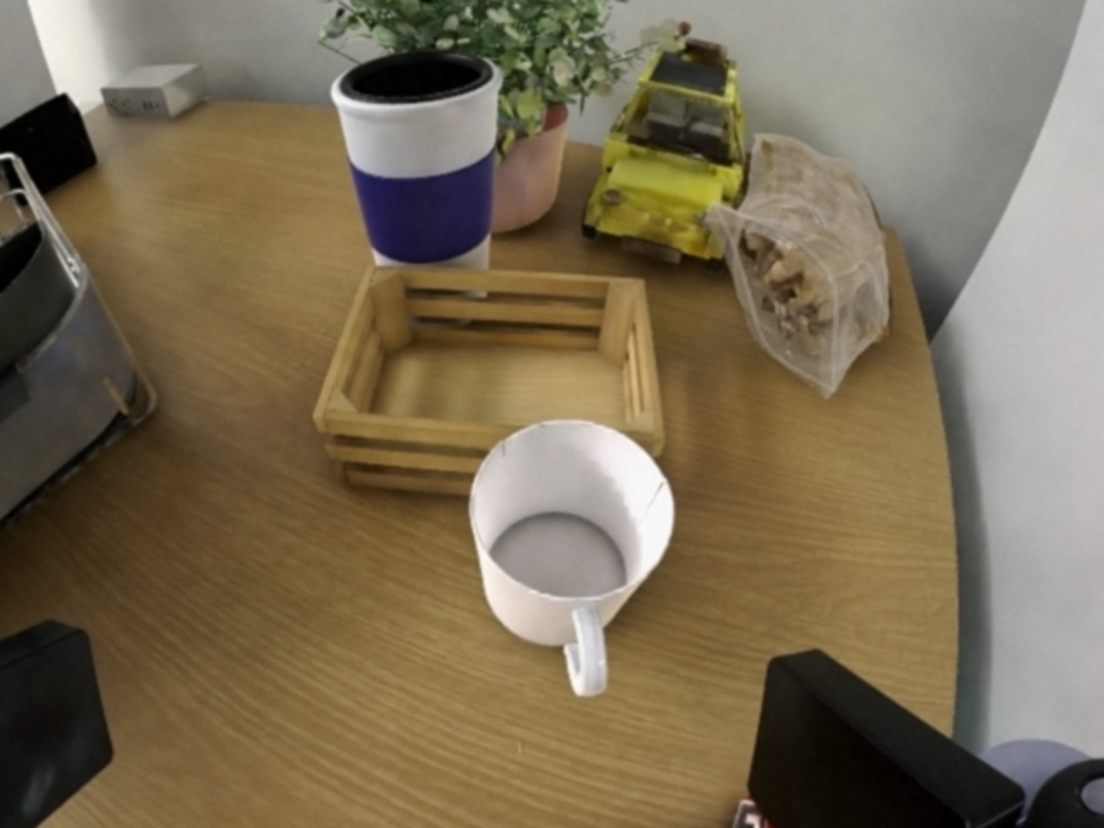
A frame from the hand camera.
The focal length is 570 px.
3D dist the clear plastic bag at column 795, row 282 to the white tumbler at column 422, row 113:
21 centimetres
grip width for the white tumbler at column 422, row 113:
8 centimetres
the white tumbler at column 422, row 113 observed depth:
25 centimetres
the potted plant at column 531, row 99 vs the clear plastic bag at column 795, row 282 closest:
The clear plastic bag
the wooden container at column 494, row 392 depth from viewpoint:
33 centimetres
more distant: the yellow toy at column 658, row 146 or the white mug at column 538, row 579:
The yellow toy
